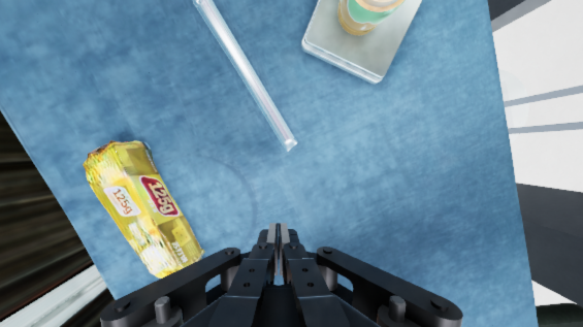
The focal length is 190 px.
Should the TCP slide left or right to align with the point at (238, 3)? That's left.
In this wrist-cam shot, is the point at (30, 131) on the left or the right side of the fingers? Going by the photo, left.
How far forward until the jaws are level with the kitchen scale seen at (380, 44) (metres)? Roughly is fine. 0.10 m forward.
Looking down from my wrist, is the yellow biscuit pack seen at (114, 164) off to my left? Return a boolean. true
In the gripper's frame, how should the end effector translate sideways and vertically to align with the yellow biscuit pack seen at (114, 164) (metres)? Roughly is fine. Shift 0.18 m left and 0.05 m up.
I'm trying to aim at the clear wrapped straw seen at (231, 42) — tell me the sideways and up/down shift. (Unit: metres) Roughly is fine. You'd go 0.05 m left and 0.19 m up.
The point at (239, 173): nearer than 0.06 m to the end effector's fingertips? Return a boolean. false
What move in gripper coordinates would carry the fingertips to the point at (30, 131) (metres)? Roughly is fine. Move the gripper 0.33 m left, 0.09 m up and 0.12 m forward.
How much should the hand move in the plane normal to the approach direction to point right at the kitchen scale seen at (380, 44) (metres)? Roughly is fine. That's 0.11 m right and 0.18 m up.
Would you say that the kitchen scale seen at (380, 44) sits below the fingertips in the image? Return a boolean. False.
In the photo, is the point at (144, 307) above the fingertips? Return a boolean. False.
